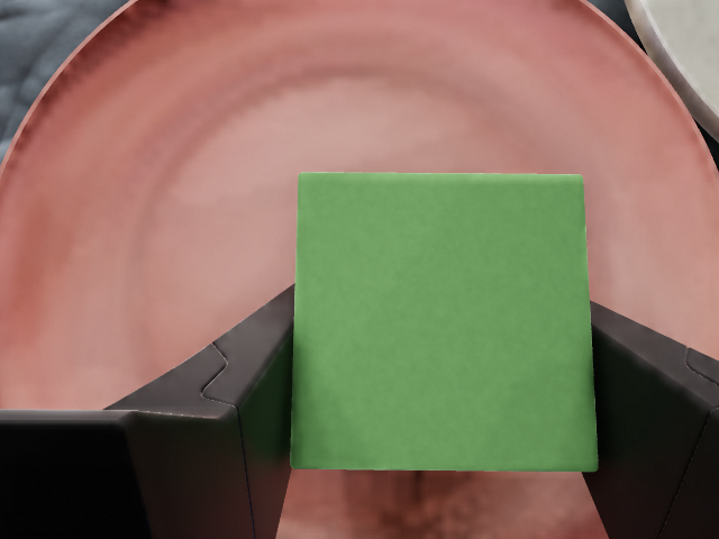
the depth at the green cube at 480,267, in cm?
8.6 centimeters
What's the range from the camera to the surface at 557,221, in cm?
8.7 centimeters
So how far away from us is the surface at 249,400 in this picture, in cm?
6.6 centimeters
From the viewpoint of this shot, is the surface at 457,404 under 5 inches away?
yes
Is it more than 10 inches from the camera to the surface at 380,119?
no
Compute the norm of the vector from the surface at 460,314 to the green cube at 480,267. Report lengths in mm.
9 millimeters
